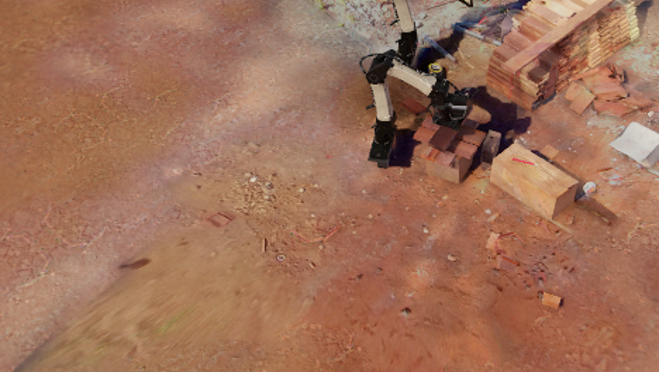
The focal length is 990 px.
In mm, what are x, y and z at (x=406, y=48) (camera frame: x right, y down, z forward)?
(334, -598, 4315)

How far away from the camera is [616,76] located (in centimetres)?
434.2

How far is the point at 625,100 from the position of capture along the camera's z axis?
167.31 inches

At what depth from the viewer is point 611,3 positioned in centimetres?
448.7

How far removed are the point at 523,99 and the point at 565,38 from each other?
30.9cm

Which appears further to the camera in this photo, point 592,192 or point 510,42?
point 510,42

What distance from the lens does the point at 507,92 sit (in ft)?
14.21

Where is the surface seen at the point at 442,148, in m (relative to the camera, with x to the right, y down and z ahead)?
(0.438, -0.144, 3.827)

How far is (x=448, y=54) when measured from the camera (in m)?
4.55

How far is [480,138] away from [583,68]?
0.80 meters

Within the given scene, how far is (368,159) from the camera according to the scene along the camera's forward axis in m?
3.96

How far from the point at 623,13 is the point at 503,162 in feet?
3.60

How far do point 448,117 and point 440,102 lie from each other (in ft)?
0.37

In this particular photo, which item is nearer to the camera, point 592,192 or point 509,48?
point 592,192

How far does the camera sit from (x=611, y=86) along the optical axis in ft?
14.14

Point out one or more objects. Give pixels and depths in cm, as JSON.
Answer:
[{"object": "wood block", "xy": [493, 140], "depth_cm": 404.2}, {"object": "pale timber block", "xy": [554, 196], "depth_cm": 377.2}, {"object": "white block", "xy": [652, 143], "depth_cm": 398.0}, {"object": "long plank", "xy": [542, 47], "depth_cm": 407.9}]

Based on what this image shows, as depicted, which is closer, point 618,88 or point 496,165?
point 496,165

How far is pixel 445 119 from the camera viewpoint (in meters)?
3.80
